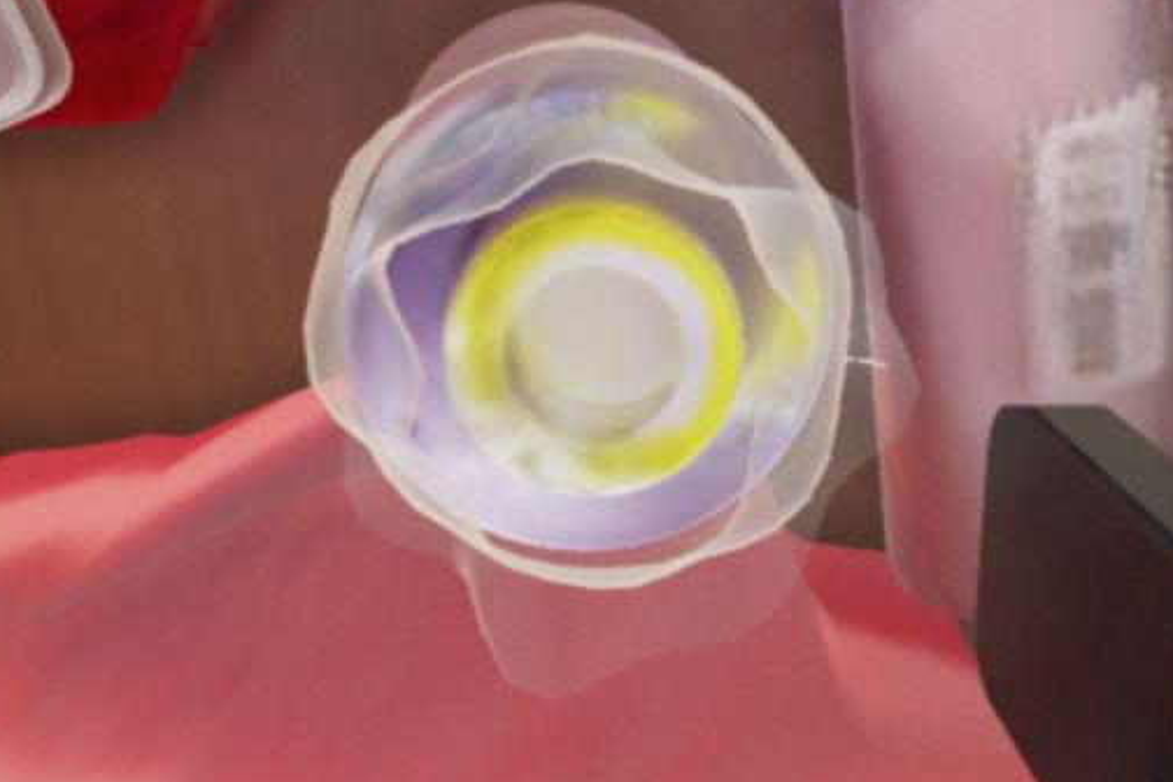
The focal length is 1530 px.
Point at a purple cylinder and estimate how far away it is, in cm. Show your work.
Location: (685, 389)
Edge pixels: (374, 137), (805, 567)
Span in the image = sqrt((805 - 374)^2 + (567 - 137)^2) = 609 px
Real span ≈ 5.3 cm
Depth = focal length * real span / span in the image = 1530 * 5.3 / 609 = 13.3 cm
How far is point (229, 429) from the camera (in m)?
0.249
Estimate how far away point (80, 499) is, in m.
0.228
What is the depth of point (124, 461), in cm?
24.3
